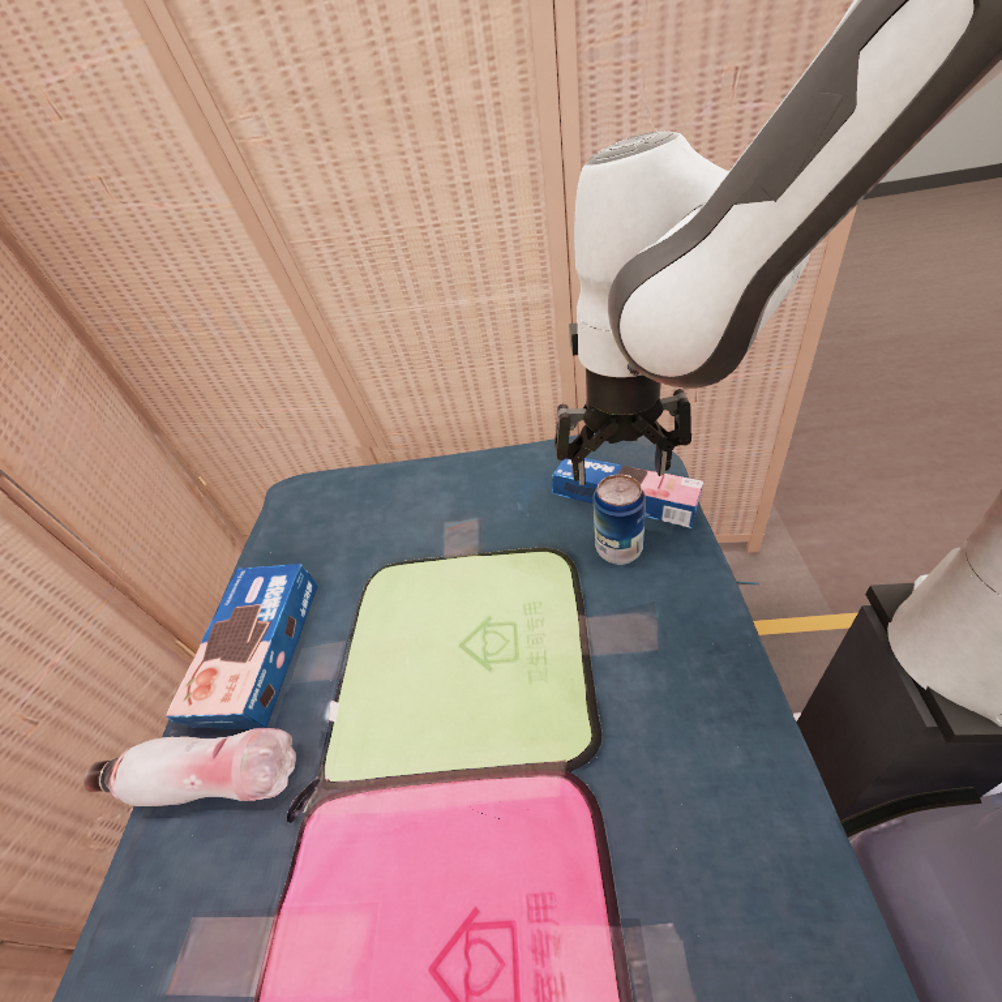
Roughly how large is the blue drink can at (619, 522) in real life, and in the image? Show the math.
Physical size ≈ 12.0 cm
Edge pixels: (619, 474), (619, 564)
Apparent size = 564 − 474 = 90 px
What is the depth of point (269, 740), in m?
0.537
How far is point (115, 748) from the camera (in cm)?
100.0
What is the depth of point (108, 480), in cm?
111.3
